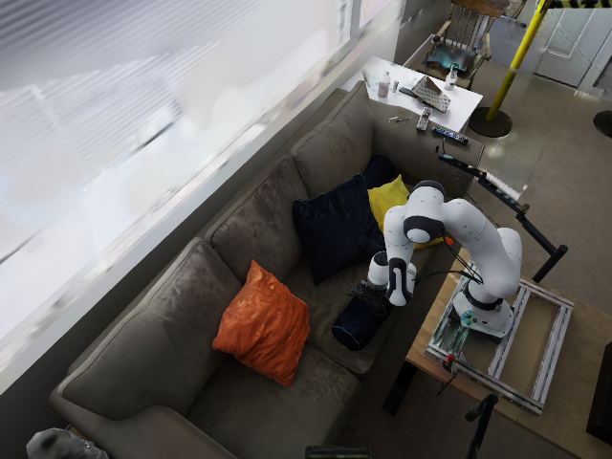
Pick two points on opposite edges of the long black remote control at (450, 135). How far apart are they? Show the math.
True size ≈ 21.1 cm
Endpoints: (432, 127), (468, 143)
Size in pixels = sqrt((468 - 432)^2 + (143 - 127)^2) = 39 px
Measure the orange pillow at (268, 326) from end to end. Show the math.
True size ≈ 36.0 cm
Endpoints: (248, 366), (288, 288)
Size in pixels = sqrt((288 - 248)^2 + (366 - 288)^2) = 88 px
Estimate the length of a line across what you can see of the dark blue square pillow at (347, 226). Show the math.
True size ≈ 38.5 cm
Endpoints: (300, 242), (374, 217)
Size in pixels = sqrt((374 - 300)^2 + (242 - 217)^2) = 78 px
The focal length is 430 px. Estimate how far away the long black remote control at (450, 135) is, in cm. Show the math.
Distance from the camera = focal length * true size / size in pixels = 430 * 21.1 / 39 = 232.6 cm
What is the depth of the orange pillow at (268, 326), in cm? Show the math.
Distance from the camera = focal length * true size / size in pixels = 430 * 36.0 / 88 = 175.9 cm
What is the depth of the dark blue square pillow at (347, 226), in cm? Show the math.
Distance from the camera = focal length * true size / size in pixels = 430 * 38.5 / 78 = 212.2 cm
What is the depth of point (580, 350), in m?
1.61
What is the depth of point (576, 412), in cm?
148.5
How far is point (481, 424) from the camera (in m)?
1.32
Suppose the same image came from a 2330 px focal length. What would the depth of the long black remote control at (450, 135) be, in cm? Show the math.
Distance from the camera = focal length * true size / size in pixels = 2330 * 21.1 / 39 = 1260.6 cm
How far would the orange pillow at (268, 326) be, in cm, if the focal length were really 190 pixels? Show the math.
Distance from the camera = focal length * true size / size in pixels = 190 * 36.0 / 88 = 77.7 cm
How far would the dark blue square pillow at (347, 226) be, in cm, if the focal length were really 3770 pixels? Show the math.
Distance from the camera = focal length * true size / size in pixels = 3770 * 38.5 / 78 = 1860.8 cm
